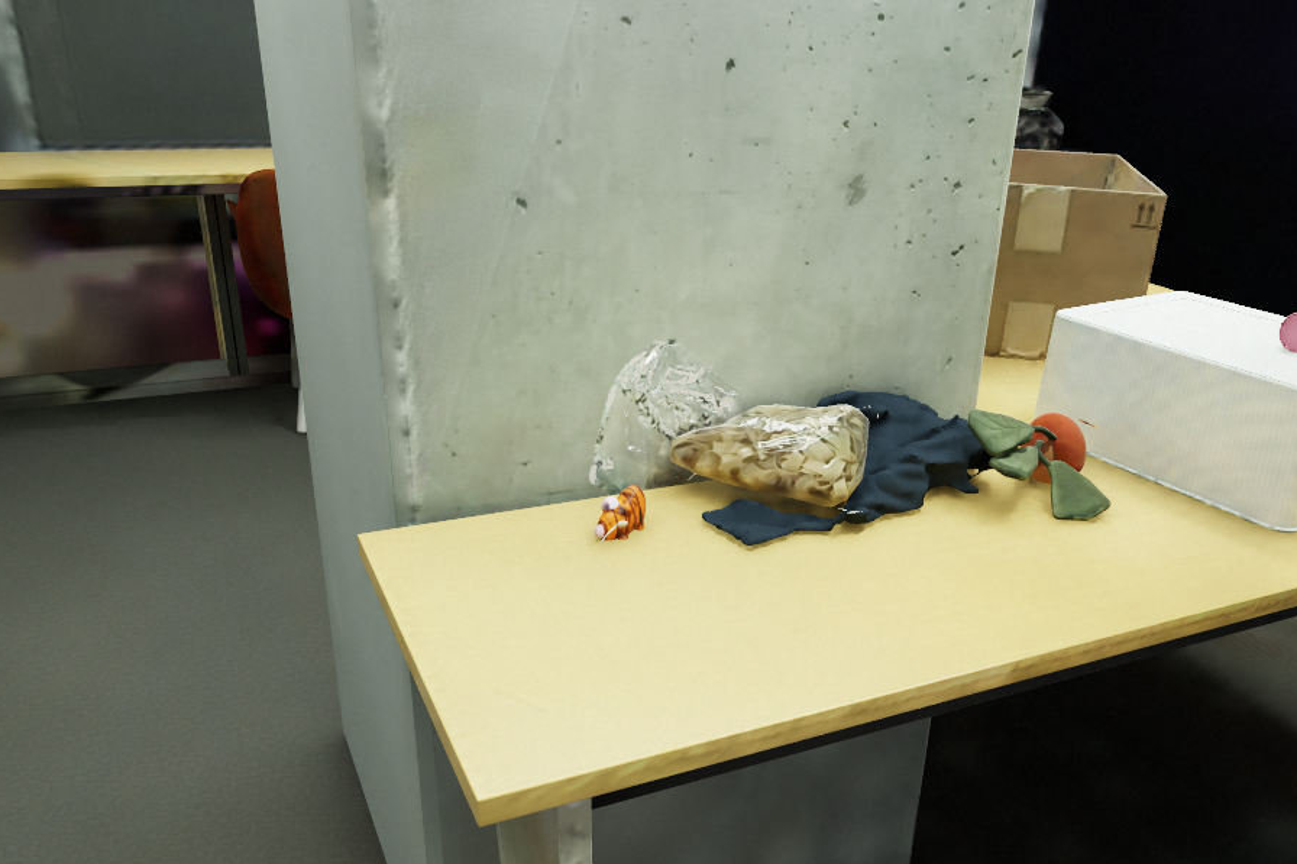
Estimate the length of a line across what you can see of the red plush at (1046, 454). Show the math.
Real size ≈ 16.4 cm
Edge pixels: (993, 412), (1110, 505)
Apparent size = sqrt((1110 - 993)^2 + (505 - 412)^2) = 149 px
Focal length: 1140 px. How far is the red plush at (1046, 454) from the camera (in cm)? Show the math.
Distance = focal length * real size / apparent size = 1140 * 16.4 / 149 = 125.5 cm
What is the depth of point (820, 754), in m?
1.59
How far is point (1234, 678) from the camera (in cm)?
238.9
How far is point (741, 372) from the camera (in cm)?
127.9
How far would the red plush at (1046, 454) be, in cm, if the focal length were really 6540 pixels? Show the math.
Distance = focal length * real size / apparent size = 6540 * 16.4 / 149 = 719.8 cm
